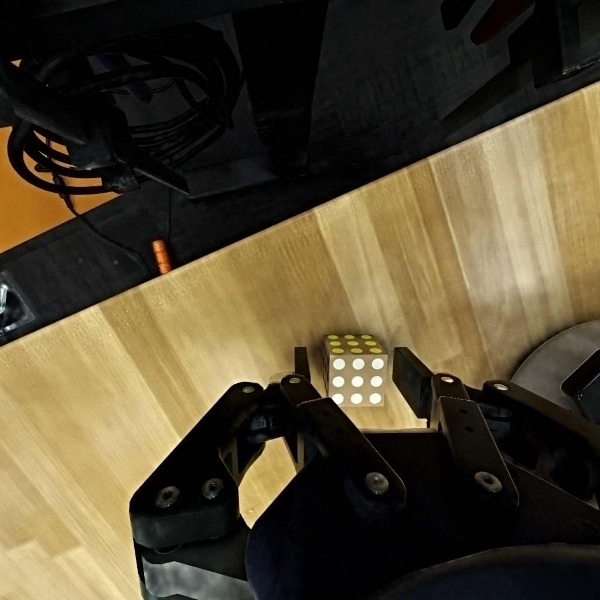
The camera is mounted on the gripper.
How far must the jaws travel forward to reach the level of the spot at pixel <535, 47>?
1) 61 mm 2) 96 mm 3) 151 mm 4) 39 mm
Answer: 4
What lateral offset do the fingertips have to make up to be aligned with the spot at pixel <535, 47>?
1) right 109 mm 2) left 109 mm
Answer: 1
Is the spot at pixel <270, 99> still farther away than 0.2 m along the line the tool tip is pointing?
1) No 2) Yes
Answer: 2
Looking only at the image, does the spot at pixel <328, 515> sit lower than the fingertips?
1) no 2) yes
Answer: 2
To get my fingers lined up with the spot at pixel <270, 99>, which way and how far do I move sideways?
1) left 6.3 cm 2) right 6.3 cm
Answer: 1
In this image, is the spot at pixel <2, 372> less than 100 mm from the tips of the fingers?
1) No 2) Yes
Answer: 1
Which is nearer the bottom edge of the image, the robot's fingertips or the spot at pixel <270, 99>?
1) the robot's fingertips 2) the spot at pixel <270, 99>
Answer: 1
